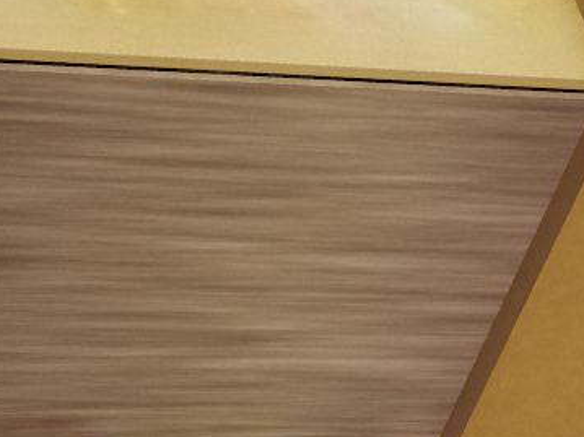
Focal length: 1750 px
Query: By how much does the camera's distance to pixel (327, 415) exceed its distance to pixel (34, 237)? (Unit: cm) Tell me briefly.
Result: Looks like 19.2 centimetres.
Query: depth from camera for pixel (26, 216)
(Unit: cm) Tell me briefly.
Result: Close to 107.1 centimetres.
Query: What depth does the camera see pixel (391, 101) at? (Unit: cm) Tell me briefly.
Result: It's about 105.4 centimetres away.
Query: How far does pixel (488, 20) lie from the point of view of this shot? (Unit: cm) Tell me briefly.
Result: Its depth is about 110.2 centimetres.
